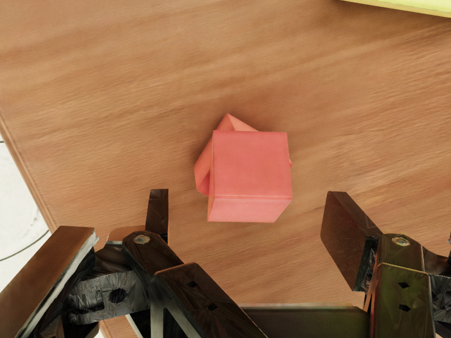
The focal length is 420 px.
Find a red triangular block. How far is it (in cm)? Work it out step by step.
Position in the image: (248, 157)
Endpoints: (249, 222), (252, 131)
Span in the image = sqrt((252 - 249)**2 + (222 - 131)**2) = 91 px
True span ~ 3.8 cm
Depth = focal length * true span / span in the image = 420 * 3.8 / 91 = 17.5 cm
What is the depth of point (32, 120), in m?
0.189
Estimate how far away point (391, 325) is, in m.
0.086
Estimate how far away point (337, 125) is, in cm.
19.7
